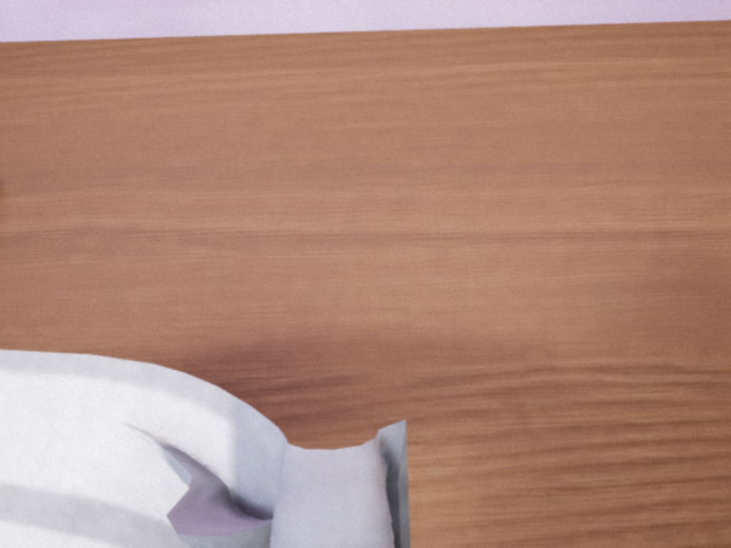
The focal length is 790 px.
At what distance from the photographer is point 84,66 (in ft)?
1.716

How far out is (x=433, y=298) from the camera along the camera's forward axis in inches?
16.72

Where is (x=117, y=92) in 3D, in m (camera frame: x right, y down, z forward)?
(-0.160, -0.117, 0.510)

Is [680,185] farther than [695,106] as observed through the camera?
No

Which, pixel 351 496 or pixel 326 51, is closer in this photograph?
pixel 351 496

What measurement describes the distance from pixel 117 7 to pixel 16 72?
8.0cm

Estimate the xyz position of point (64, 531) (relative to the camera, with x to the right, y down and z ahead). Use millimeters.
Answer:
(-48, 41, 126)

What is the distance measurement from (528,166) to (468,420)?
6.57 inches

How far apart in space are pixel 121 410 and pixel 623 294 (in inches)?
13.95

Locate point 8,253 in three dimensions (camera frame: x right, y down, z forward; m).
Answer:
(-0.201, -0.012, 0.444)

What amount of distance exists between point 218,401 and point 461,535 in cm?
28.2

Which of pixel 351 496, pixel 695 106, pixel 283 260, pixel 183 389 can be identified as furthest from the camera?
pixel 695 106

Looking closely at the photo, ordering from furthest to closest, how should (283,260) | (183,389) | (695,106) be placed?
(695,106)
(283,260)
(183,389)

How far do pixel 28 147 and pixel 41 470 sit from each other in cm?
40.6

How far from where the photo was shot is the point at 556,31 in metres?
0.535

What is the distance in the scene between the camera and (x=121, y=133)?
49.1 centimetres

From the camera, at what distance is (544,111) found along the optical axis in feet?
1.627

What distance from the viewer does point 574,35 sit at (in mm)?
532

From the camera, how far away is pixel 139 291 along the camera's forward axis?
429mm

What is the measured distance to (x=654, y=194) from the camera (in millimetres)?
460

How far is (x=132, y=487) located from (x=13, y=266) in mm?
362

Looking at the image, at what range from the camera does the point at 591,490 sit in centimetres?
36.8

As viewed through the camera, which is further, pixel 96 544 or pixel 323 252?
pixel 323 252
